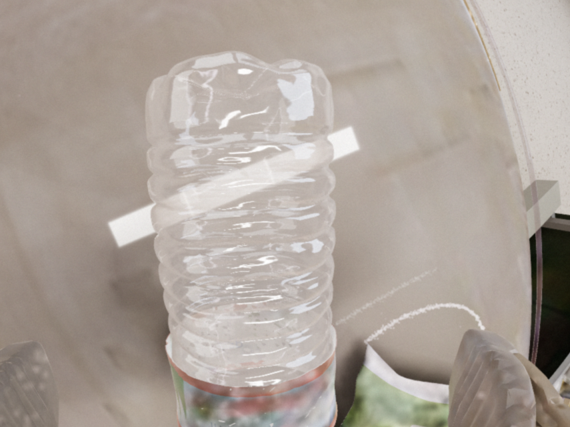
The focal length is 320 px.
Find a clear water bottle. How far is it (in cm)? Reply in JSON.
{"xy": [245, 166], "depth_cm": 7.7}
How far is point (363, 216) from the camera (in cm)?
15.4
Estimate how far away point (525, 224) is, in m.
0.19
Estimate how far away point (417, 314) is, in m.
0.17
